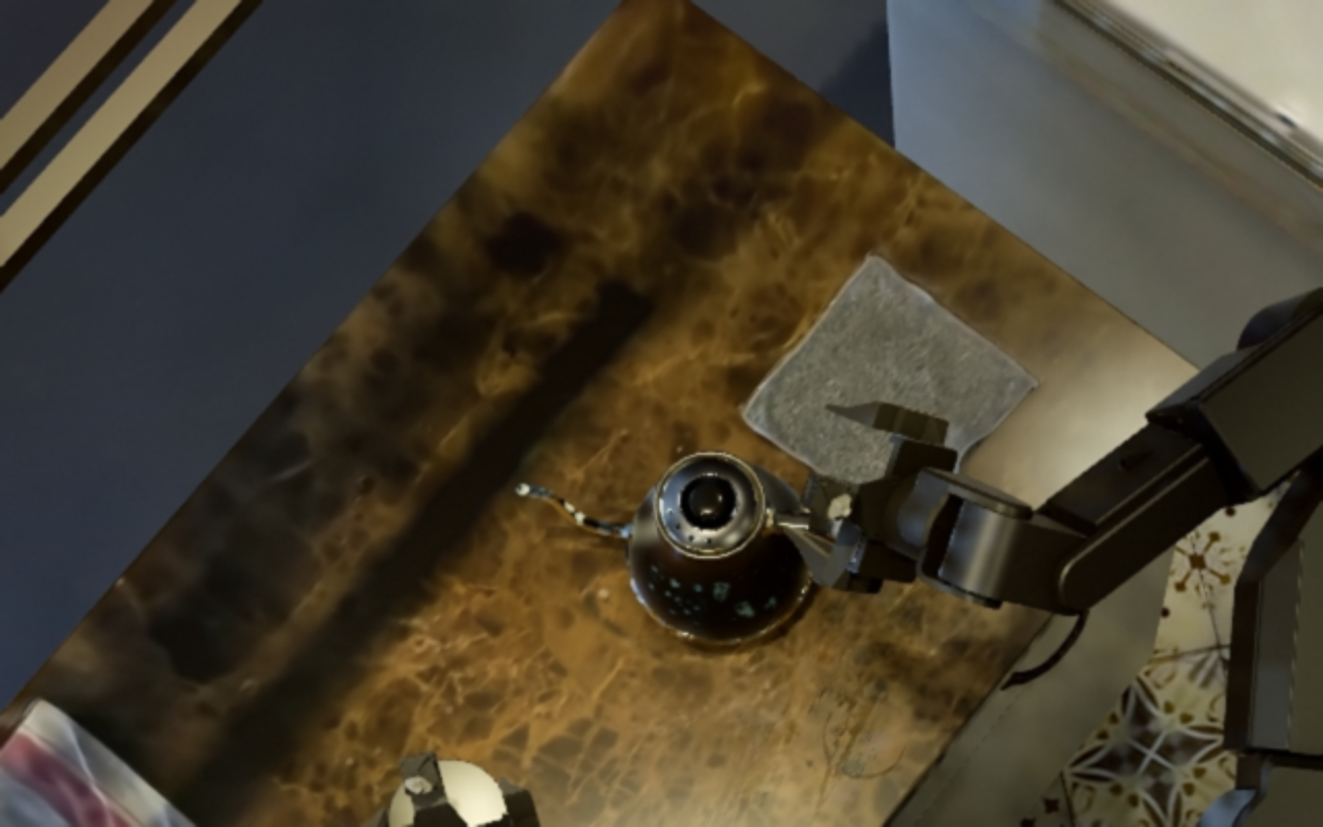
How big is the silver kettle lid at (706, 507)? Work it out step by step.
Actual size ≈ 7.9 cm
Endpoints: (675, 539), (744, 470)
Apparent size = √((744 − 675)² + (539 − 470)²) = 98 px
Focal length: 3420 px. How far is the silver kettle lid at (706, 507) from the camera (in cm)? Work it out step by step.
Depth = focal length × actual size ÷ apparent size = 3420 × 7.9 ÷ 98 = 275.7 cm
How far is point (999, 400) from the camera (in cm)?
290.7
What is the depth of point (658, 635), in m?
2.873
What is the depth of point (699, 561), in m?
2.719
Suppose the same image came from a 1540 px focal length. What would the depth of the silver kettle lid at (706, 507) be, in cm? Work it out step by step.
Depth = focal length × actual size ÷ apparent size = 1540 × 7.9 ÷ 98 = 124.1 cm
